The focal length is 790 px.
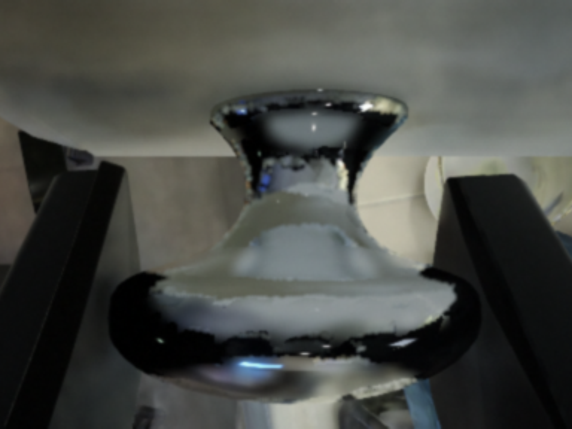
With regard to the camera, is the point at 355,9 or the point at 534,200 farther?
the point at 534,200

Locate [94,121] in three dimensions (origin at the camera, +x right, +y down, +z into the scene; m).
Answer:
(-0.018, -0.009, 0.074)

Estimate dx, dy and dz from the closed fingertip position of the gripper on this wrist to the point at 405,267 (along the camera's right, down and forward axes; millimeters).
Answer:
(9, 0, -19)

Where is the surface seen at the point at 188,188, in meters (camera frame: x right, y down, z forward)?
(-0.184, -0.049, 1.485)

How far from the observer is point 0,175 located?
1.48 m

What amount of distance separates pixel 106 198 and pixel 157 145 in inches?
0.96

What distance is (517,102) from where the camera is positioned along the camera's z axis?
6.7cm

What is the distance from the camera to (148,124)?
0.249ft

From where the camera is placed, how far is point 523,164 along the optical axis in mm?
560

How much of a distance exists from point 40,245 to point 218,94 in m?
0.02

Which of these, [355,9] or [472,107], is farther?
[472,107]

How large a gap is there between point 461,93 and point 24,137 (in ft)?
4.59

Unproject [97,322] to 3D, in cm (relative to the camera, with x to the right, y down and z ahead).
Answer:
(-1.4, 0.8, 5.8)

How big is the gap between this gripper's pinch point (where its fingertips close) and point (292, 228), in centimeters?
1.7

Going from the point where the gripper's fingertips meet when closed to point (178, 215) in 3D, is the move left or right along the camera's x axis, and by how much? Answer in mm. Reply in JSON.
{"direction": "left", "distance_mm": 203}

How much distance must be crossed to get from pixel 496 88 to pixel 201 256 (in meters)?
0.03

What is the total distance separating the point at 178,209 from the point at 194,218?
3.5cm

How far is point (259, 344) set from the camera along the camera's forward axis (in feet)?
0.17

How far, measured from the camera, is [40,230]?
0.06m

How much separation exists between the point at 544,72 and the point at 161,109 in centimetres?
3.2

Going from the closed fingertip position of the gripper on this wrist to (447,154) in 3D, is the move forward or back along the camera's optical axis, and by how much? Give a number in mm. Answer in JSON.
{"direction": "forward", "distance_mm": 18}

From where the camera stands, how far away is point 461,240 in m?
0.07

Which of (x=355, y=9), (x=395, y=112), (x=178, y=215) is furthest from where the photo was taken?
(x=178, y=215)

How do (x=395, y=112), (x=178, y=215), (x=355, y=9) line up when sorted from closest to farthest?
(x=355, y=9) < (x=395, y=112) < (x=178, y=215)

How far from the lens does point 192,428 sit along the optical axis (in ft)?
4.76

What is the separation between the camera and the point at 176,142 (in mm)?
87

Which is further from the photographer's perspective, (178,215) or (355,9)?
(178,215)
